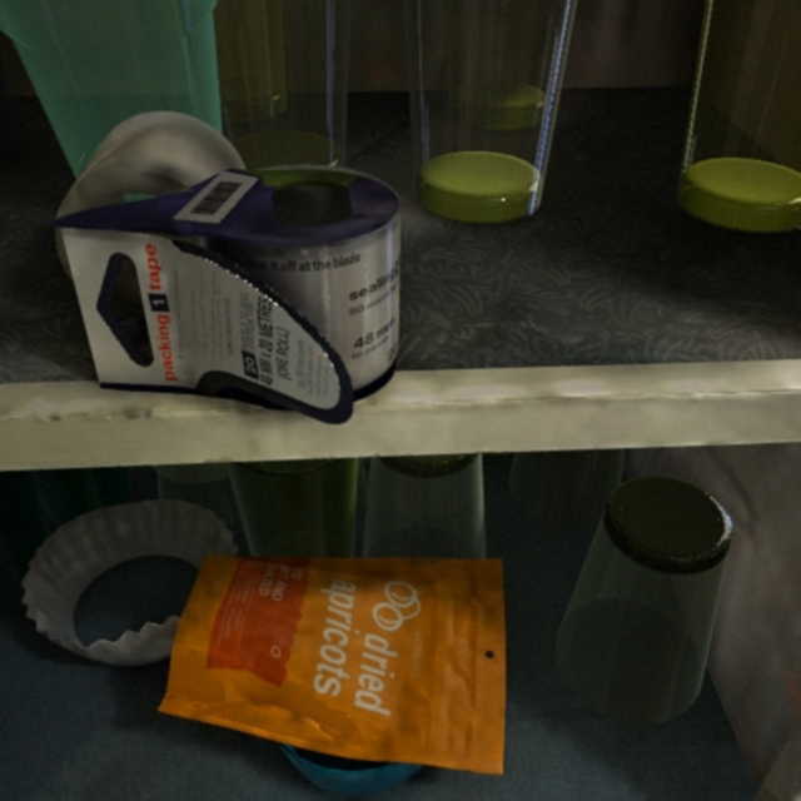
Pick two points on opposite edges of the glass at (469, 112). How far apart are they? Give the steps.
Physical size ≈ 5.9 cm
Opposite edges: (410, 112), (556, 112)
Size in pixels = 556 − 410 = 146 px
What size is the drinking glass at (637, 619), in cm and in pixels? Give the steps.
Physical size ≈ 15.2 cm
Opposite edges: (617, 719), (666, 475)
Size in pixels = √((666 − 617)² + (719 − 475)²) = 249 px
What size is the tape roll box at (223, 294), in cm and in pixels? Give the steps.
Physical size ≈ 9.1 cm
Opposite edges: (77, 294), (399, 294)
Size in pixels = 399 − 77 = 322 px
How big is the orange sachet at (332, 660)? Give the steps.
Physical size ≈ 18.2 cm
Opposite edges: (171, 656), (505, 666)
Size in pixels = √((505 − 171)² + (666 − 656)²) = 334 px
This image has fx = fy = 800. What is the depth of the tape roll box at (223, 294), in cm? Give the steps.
Depth = focal length × physical size ÷ size in pixels = 800 × 9.1 ÷ 322 = 22.6 cm
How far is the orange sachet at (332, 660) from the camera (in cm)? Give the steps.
Depth = focal length × physical size ÷ size in pixels = 800 × 18.2 ÷ 334 = 43.6 cm
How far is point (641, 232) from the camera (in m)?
0.332
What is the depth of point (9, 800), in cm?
44.5
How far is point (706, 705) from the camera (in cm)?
49.0
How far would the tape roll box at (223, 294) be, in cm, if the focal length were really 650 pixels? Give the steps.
Depth = focal length × physical size ÷ size in pixels = 650 × 9.1 ÷ 322 = 18.4 cm
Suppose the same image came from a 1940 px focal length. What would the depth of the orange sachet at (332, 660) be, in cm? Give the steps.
Depth = focal length × physical size ÷ size in pixels = 1940 × 18.2 ÷ 334 = 105.7 cm
